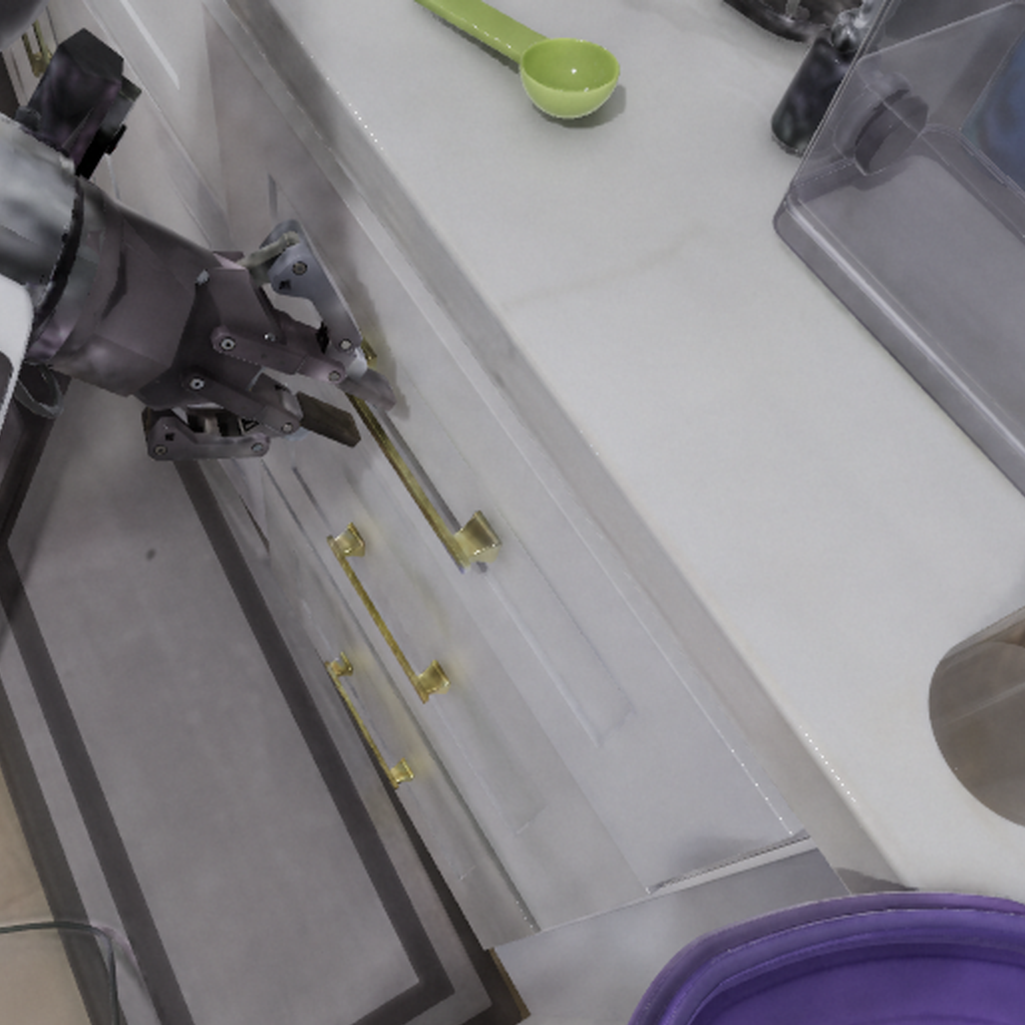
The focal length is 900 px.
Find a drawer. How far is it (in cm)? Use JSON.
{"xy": [345, 639], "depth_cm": 91.7}
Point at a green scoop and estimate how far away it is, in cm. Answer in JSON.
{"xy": [551, 62], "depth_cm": 39.8}
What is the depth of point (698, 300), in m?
0.36
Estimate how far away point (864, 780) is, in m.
0.29
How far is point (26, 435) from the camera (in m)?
1.19
